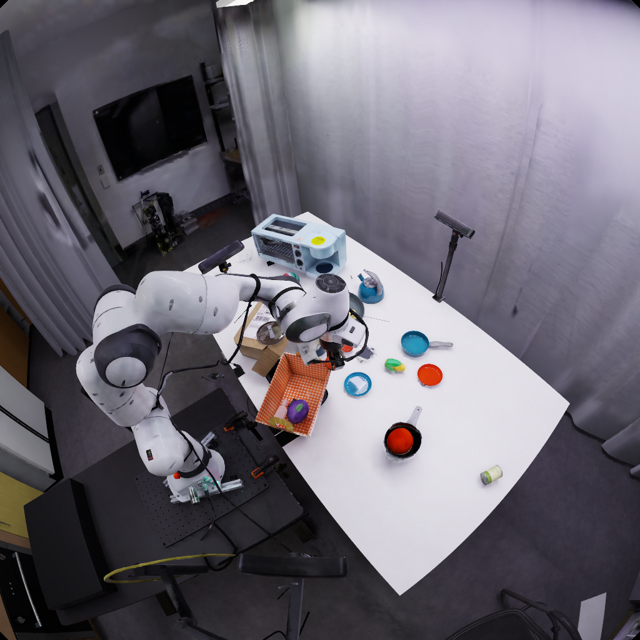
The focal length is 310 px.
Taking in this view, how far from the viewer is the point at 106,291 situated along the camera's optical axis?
1.560 feet

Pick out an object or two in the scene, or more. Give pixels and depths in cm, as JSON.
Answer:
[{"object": "light blue toaster oven", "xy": [280, 231], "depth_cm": 148.9}, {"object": "red plate", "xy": [427, 374], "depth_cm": 107.3}, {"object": "glass lid", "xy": [266, 331], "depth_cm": 111.7}, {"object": "blue frying pan", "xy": [411, 344], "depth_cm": 116.9}, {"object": "black office chair", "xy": [487, 624], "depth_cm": 65.0}, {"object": "small blue plate", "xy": [359, 382], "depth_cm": 108.7}]

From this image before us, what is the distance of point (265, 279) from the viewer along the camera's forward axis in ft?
2.330

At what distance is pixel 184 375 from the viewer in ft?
6.958

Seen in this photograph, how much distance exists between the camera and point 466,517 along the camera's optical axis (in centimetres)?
72.0

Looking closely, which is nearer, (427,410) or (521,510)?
(427,410)

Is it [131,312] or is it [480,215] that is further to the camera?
[480,215]

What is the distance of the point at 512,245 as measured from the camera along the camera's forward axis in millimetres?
1320

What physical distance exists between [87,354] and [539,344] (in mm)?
1987

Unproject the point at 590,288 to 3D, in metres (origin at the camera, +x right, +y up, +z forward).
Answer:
(1.279, 0.149, 1.052)

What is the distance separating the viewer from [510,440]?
0.853 meters

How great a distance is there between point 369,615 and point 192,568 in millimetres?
1030

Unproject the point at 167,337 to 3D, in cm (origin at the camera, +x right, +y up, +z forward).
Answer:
(-129.4, -14.6, 239.8)

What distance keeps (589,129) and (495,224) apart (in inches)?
27.66

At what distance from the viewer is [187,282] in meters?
0.478

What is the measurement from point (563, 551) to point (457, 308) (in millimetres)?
1717

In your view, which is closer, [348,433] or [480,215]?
[348,433]

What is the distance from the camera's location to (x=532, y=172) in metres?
1.015
